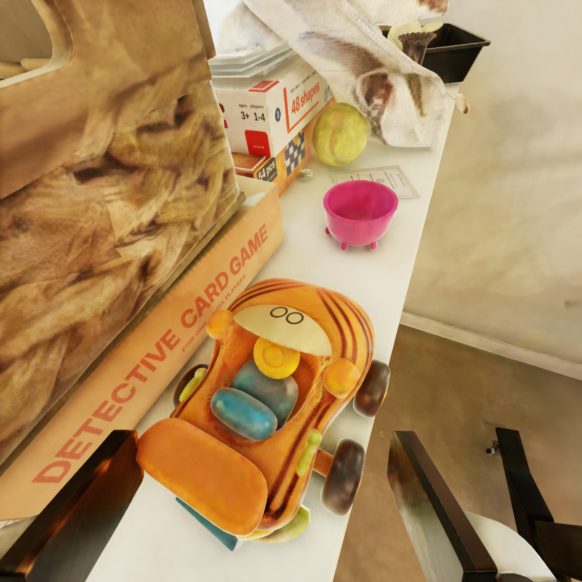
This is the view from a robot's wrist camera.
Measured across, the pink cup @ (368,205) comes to 5.2 cm.
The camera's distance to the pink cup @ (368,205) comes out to 23.6 cm.
